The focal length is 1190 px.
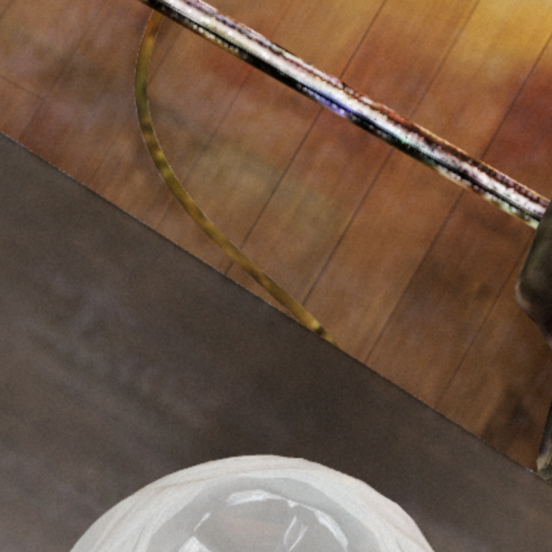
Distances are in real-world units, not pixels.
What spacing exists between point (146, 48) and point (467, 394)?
0.300 meters

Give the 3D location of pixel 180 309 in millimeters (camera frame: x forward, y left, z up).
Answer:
(299, 24, -9)

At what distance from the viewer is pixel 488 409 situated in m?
0.747

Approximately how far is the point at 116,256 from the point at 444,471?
0.098 m

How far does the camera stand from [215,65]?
778 mm

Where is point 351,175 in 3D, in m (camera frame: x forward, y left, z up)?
(0.768, -0.049, 0.064)

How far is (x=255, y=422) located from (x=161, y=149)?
1.598 feet

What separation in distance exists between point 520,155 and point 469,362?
0.451 feet

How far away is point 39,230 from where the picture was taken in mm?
302

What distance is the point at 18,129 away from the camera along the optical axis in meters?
0.772

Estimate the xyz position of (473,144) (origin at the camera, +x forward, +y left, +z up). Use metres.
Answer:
(0.771, -0.127, 0.085)

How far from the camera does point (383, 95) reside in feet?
2.544

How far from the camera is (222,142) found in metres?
0.771

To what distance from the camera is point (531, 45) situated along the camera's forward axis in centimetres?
78.0

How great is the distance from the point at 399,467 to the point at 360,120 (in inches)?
15.17

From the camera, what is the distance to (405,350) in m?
0.752

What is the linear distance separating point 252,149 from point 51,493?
19.60 inches

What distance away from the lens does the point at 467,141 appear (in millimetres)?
771
